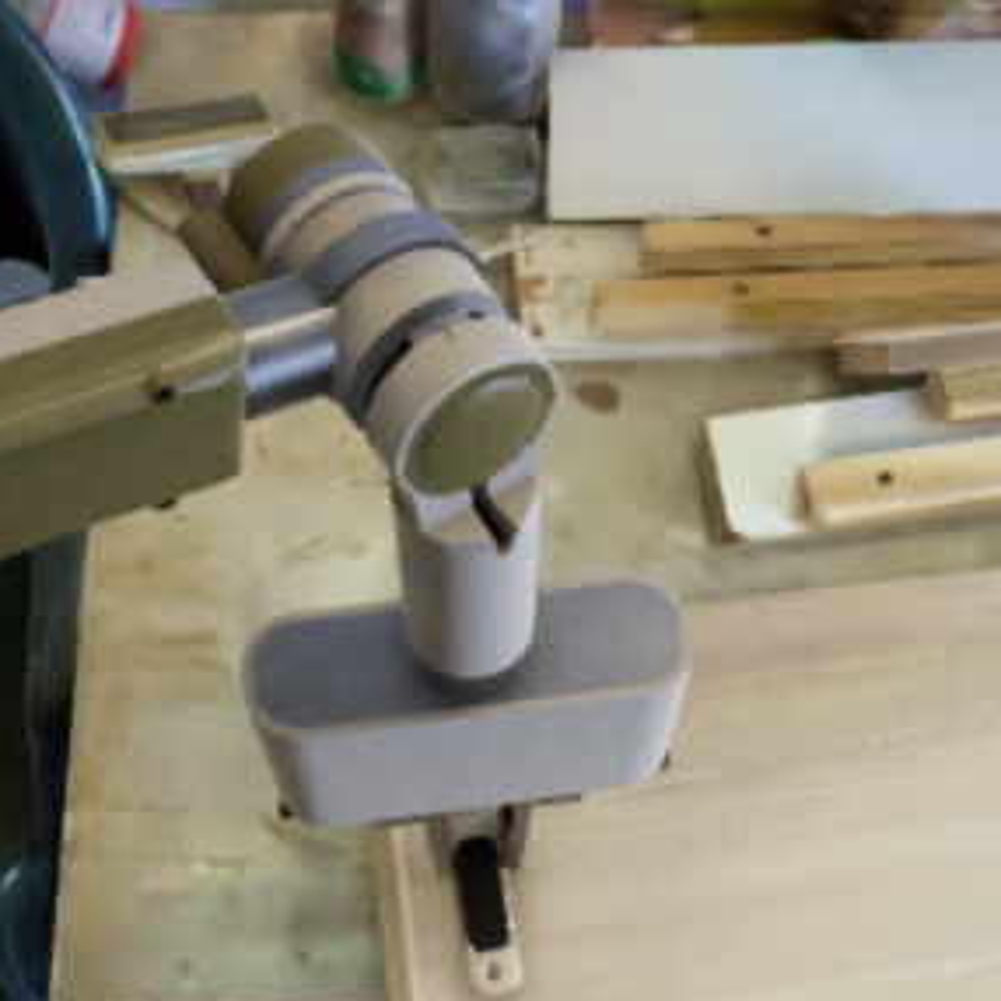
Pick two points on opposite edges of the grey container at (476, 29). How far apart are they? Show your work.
True span ≈ 6.8 cm
Opposite edges: (431, 29), (559, 29)
Span in the image = 559 − 431 = 128 px
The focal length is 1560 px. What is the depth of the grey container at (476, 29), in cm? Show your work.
Depth = focal length × true span / span in the image = 1560 × 6.8 / 128 = 82.9 cm
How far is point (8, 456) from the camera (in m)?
0.356
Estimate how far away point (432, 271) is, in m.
0.403
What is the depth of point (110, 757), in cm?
73.3
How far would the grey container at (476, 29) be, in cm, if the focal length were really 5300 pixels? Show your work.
Depth = focal length × true span / span in the image = 5300 × 6.8 / 128 = 281.6 cm
